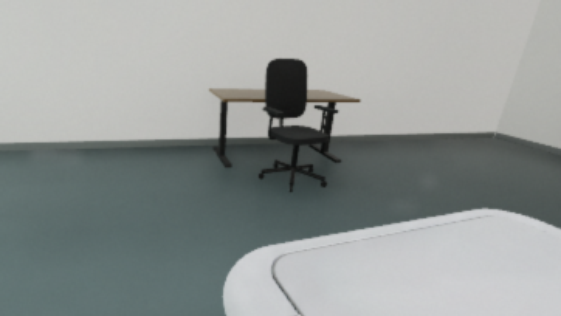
Tell me the distance from the camera to pixel (523, 279).
(A) 392 mm
(B) 188 mm
Answer: (B) 188 mm
How far away does pixel (499, 237) sit from the point where this was shot?
(A) 394 mm
(B) 228 mm
(C) 132 mm
Answer: (B) 228 mm
Could you estimate how far pixel (533, 225) is from the camera?
(A) 93 mm
(B) 254 mm
(C) 154 mm
Answer: (B) 254 mm
How much distance separates the camera from pixel (482, 307)?
(A) 354 mm
(B) 162 mm
Answer: (B) 162 mm
Tell me: pixel (86, 281) or pixel (524, 267), which is nearer the camera?
(A) pixel (86, 281)
(B) pixel (524, 267)
Answer: (B) pixel (524, 267)
Need depth of pixel (400, 236) from the camera.
(A) 60 mm
(B) 400 mm
(C) 113 mm
(D) 212 mm
Answer: (D) 212 mm
